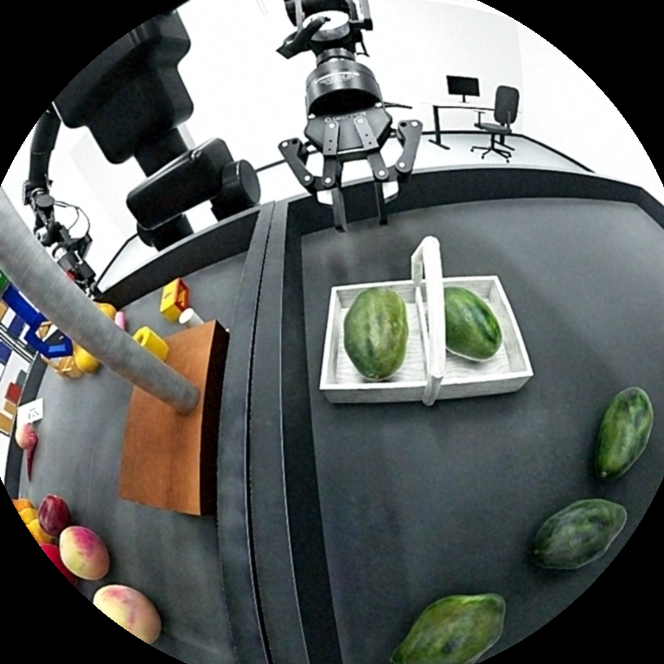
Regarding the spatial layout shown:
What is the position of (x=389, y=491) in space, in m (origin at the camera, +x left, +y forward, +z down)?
(-0.047, 0.172, 0.130)

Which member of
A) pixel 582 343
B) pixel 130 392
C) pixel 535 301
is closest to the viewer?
pixel 582 343

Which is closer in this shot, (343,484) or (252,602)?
(252,602)

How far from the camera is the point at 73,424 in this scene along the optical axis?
30.5 centimetres

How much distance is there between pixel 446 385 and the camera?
0.179 meters

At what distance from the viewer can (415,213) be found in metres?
0.385

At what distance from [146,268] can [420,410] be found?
1.841 ft

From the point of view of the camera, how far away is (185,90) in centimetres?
28.9

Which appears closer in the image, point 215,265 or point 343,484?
point 343,484

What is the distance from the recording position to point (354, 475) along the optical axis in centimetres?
18.7

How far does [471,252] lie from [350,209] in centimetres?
20.8

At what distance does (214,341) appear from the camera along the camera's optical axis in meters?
0.211

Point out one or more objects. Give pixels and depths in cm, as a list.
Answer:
- green fruit [386,355]: 19.0 cm
- yellow box [171,296]: 36.6 cm

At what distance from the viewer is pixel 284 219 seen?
12.80 inches

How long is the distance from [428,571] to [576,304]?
13.32 inches

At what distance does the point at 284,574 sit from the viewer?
0.096 m

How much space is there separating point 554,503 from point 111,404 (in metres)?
0.608

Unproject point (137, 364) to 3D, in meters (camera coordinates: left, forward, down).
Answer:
(0.120, 0.120, 0.020)
